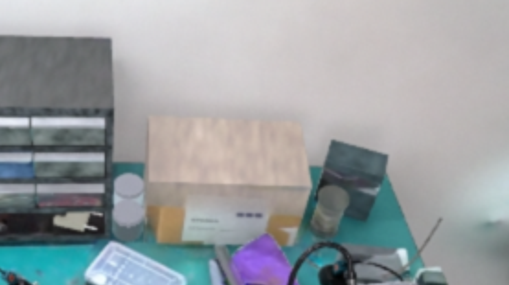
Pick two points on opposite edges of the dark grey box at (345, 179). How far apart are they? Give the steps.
Physical span ~ 11.1 cm
Edges: (321, 172), (378, 189)
Span in pixels = sqrt((378 - 321)**2 + (189 - 172)**2) = 59 px
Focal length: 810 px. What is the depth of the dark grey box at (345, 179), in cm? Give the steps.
Distance = focal length * physical span / span in pixels = 810 * 11.1 / 59 = 152.4 cm
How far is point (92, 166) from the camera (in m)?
1.333
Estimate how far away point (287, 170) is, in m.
1.414
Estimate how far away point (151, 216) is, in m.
1.429
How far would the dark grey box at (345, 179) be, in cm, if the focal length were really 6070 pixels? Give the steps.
Distance = focal length * physical span / span in pixels = 6070 * 11.1 / 59 = 1142.0 cm
